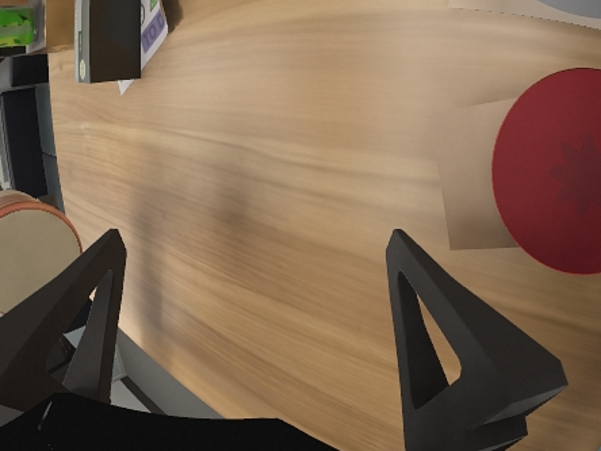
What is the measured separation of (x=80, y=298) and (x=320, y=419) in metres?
0.392

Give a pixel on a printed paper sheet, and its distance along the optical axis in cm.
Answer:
(156, 26), 38.0 cm

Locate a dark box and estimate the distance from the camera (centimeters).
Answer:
(106, 45), 37.1 centimeters

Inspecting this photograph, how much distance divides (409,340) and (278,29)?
0.896 feet

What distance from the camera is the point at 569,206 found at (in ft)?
0.440

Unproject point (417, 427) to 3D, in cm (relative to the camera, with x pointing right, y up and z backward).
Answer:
(3.9, -6.6, -10.5)

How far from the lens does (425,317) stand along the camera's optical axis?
0.287m

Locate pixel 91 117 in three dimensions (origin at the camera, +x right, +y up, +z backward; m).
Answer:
(-0.367, 0.188, -0.559)

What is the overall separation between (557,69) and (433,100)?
89 mm

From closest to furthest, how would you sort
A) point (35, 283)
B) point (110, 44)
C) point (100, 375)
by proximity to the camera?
point (100, 375)
point (35, 283)
point (110, 44)

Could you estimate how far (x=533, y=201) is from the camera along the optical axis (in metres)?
0.144

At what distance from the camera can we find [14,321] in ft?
0.229

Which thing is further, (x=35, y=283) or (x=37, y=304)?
(x=35, y=283)

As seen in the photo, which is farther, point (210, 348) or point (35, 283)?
point (210, 348)

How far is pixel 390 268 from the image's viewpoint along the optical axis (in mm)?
133

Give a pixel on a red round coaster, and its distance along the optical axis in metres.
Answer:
[566,129], 0.126 metres

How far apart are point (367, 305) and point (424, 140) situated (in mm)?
151

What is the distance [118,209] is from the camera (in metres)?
0.575

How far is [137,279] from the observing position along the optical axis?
1.986ft

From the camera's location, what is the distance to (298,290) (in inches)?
14.41
